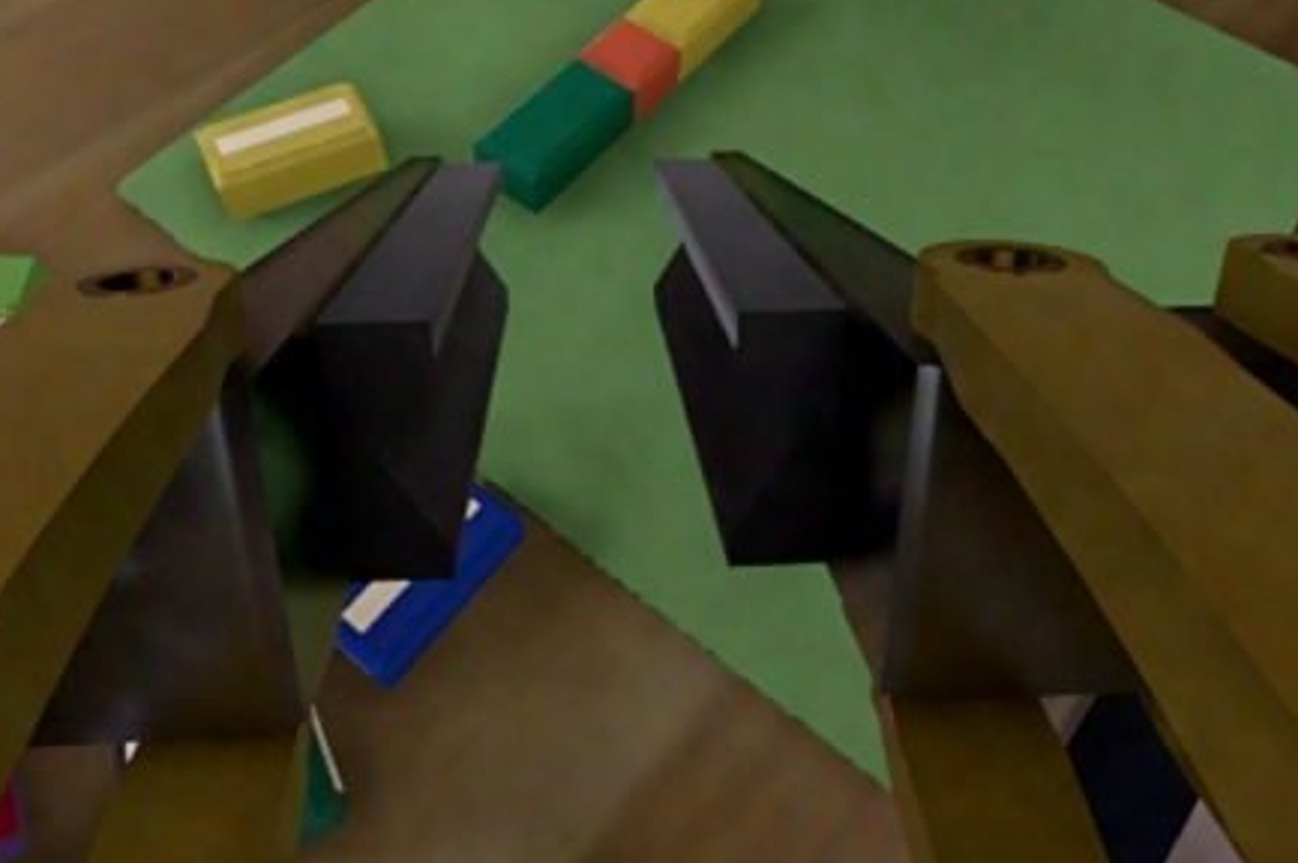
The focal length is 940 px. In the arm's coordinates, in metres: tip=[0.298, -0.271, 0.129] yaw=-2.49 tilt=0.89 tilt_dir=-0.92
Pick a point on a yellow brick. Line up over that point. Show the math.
Yellow brick: pixel (295, 133)
Going straight down, the gripper lands at: (583, 403)
Offset right in the image ≈ -0.054 m
Offset up in the image ≈ 0.055 m
Image right, in the arm's axes = (cos(yaw), sin(yaw)) = (cos(-2.49), sin(-2.49)) = (-0.795, -0.606)
Image up, in the arm's axes = (-sin(yaw), cos(yaw)) = (0.606, -0.795)
Move = offset right * image right + offset up * image up = -0.054 * (-0.795, -0.606) + 0.055 * (0.606, -0.795) = (0.076, -0.011) m
New position = tip + move = (0.298, -0.271) + (0.076, -0.011) = (0.374, -0.282) m
Length of the move = sqrt(0.076^2 + (-0.011)^2) = 0.077 m
Already lined up (within 0.02 m)? 0.077 >= 0.02, so no
